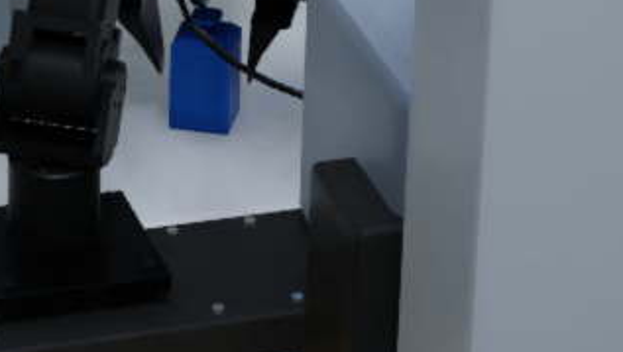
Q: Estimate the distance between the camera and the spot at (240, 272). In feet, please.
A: approx. 9.1 feet
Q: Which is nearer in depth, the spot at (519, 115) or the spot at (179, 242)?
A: the spot at (519, 115)
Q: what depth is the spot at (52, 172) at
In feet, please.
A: approx. 8.9 feet
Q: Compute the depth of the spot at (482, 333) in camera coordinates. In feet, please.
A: approx. 8.2 feet
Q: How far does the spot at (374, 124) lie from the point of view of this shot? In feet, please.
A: approx. 8.6 feet
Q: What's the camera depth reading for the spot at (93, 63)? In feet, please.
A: approx. 8.8 feet
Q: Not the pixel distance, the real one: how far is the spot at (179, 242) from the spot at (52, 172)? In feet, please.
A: approx. 0.4 feet
